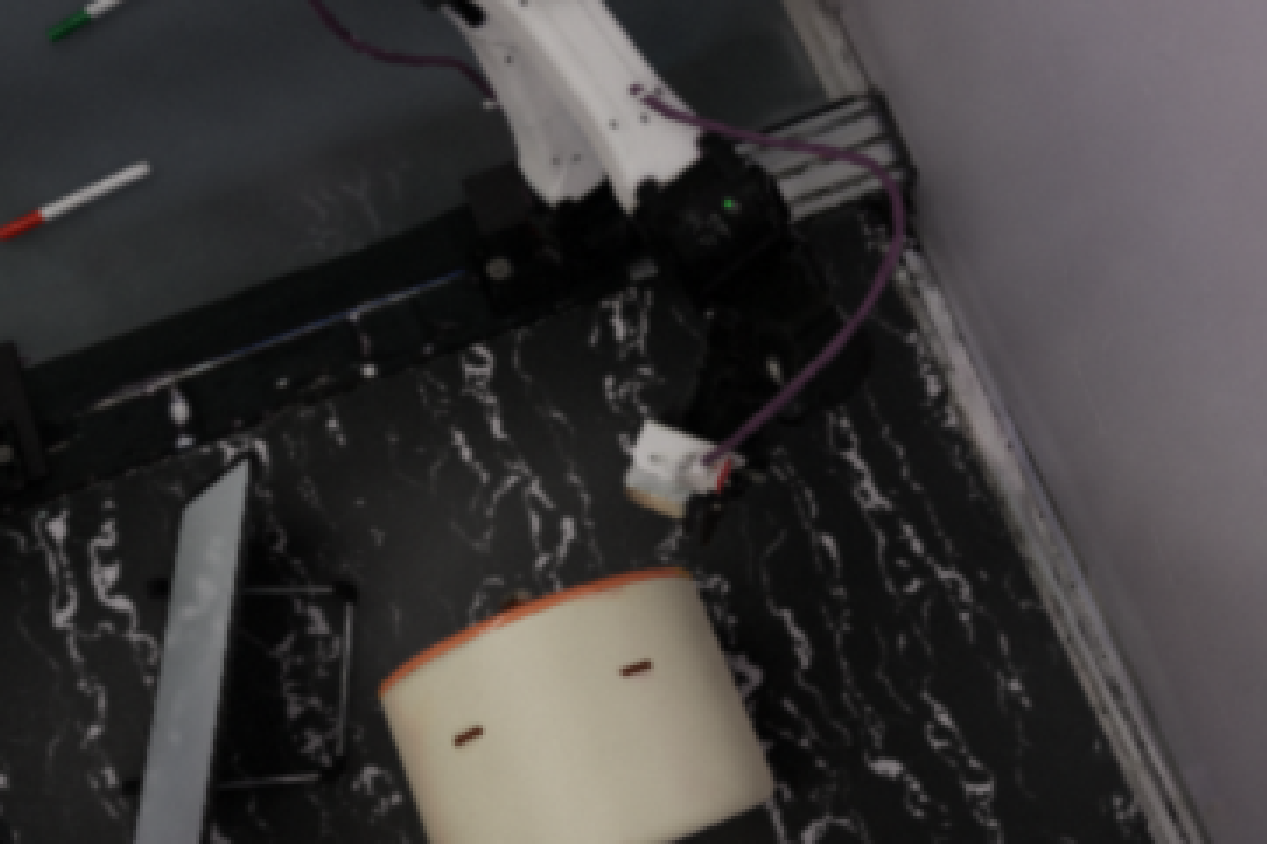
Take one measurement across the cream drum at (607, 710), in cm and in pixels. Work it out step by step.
Real size ≈ 22.6 cm
Edge pixels: (413, 791), (727, 662)
Apparent size = √((727 − 413)² + (791 − 662)²) = 339 px
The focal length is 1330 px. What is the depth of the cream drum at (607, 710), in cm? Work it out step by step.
Distance = focal length × real size / apparent size = 1330 × 22.6 / 339 = 88.7 cm
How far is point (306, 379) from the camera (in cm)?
115.7
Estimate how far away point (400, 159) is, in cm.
120.7
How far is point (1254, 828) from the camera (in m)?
1.017
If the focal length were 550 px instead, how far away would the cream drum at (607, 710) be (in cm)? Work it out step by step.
Distance = focal length × real size / apparent size = 550 × 22.6 / 339 = 36.7 cm
